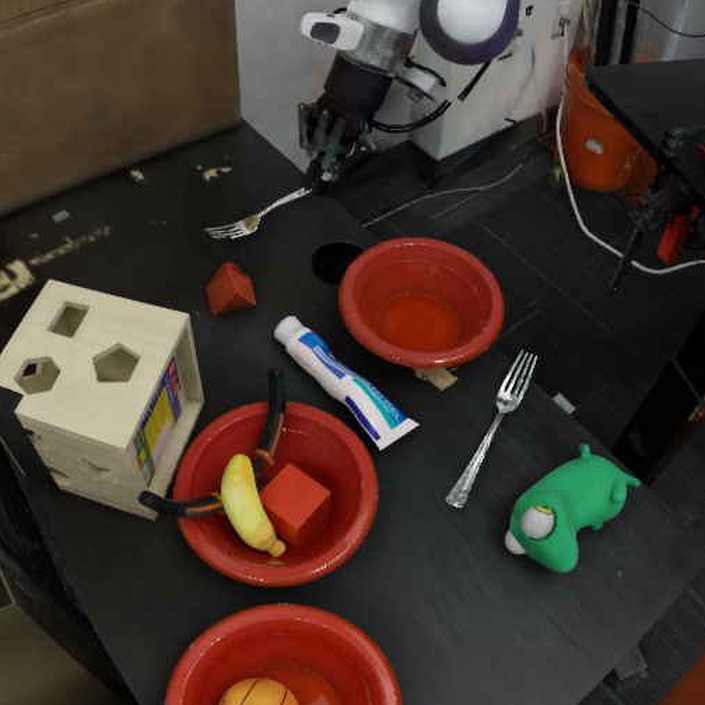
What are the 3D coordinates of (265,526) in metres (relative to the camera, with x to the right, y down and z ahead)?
(-0.071, 0.147, 0.574)

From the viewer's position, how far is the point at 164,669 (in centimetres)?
53.9

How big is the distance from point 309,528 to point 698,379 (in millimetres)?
556

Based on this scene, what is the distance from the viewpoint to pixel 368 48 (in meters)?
0.717

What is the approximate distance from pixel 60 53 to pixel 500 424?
0.648m

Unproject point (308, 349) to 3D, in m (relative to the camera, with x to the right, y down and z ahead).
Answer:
(-0.044, -0.003, 0.708)

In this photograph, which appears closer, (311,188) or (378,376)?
(378,376)

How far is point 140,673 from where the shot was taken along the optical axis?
21.04 inches

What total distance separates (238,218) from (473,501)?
45.3cm

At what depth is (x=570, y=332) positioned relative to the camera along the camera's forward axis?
1742 mm

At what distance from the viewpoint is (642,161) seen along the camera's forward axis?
2.202 meters

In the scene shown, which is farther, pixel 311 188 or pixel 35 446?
pixel 311 188

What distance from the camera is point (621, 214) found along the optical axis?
79.78 inches

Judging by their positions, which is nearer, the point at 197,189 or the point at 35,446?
the point at 35,446

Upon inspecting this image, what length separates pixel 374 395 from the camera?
2.238ft

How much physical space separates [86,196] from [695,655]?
139.2cm

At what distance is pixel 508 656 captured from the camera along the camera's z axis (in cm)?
56.4

